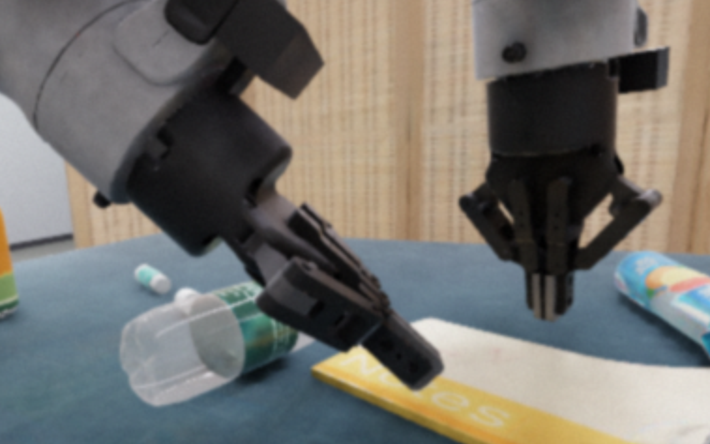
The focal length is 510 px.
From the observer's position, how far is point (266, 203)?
0.239 m

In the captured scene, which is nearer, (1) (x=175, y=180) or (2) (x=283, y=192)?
(1) (x=175, y=180)

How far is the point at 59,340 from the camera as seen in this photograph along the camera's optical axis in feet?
1.416

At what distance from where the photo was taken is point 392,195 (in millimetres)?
1182

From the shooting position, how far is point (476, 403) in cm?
30.5

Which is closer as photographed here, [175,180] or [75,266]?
[175,180]

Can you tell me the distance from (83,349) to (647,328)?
1.570 feet

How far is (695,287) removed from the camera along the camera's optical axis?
16.51 inches

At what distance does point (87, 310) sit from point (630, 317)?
54.1 cm

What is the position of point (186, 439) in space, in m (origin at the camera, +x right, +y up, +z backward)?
(-0.099, -0.127, -0.272)

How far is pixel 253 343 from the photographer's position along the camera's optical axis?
340 millimetres

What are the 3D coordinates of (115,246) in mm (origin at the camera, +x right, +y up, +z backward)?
(-479, -48, -938)

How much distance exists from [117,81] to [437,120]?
0.963 m

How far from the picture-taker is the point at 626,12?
1.058 feet

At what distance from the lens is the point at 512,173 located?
1.247ft

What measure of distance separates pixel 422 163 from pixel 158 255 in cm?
59.6

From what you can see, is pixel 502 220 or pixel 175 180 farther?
pixel 502 220
